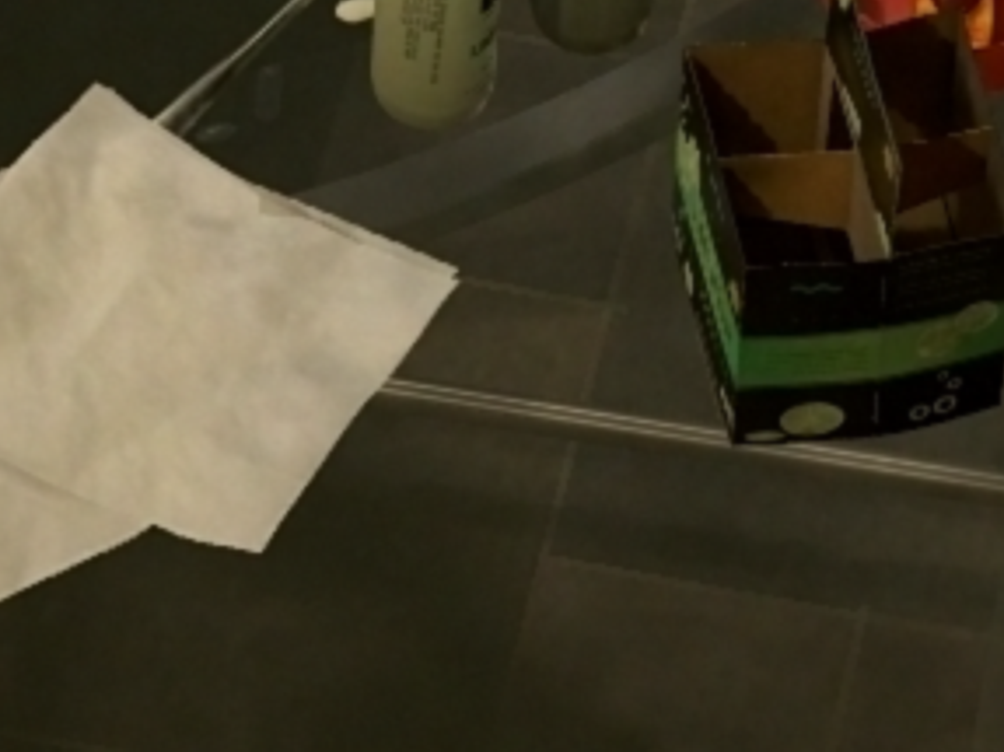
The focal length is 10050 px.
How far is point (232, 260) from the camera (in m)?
3.89
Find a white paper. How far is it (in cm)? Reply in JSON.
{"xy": [183, 389], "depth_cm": 384.3}
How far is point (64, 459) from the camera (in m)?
3.81
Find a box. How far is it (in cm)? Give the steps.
Pixel: (834, 281)
Opposite edges: (799, 39), (898, 433)
Apparent size = sqrt((898 - 799)^2 + (433 - 39)^2) = 406 px
Physical size: about 15.7 cm
Depth = focal length * physical size / apparent size = 10050 * 15.7 / 406 = 388.6 cm
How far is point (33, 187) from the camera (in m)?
3.87
